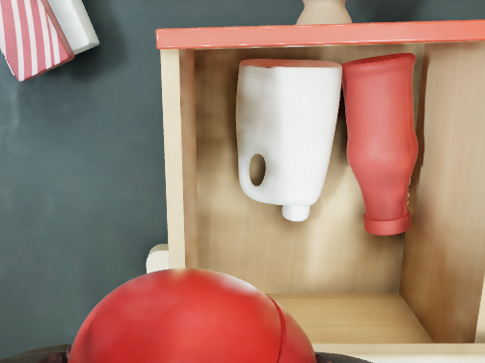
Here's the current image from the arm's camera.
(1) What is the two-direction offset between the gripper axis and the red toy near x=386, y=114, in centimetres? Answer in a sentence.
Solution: The alignment correction needed for the red toy near x=386, y=114 in the gripper frame is 7.3 centimetres right and 5.7 centimetres up.
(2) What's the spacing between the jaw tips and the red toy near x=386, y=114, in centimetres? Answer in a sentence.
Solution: The red toy near x=386, y=114 is located 13.4 centimetres from the end effector's fingertips.
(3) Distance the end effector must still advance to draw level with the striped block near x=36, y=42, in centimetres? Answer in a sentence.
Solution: Moving straight along its axis, the tool tip reaches the level of the striped block near x=36, y=42 after 10.6 centimetres.
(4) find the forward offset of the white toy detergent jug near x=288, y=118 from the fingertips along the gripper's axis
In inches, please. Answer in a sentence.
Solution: Ignoring sideways offset, the white toy detergent jug near x=288, y=118 is ahead of the fingertips along the approach axis by 3.9 inches.
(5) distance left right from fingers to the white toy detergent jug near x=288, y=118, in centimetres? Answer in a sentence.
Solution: Measured left/right from the fingertips, the white toy detergent jug near x=288, y=118 sits 3.5 centimetres right.
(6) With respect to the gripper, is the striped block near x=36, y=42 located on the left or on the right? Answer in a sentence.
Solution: To bring the tool in line with the striped block near x=36, y=42, nudge it left.
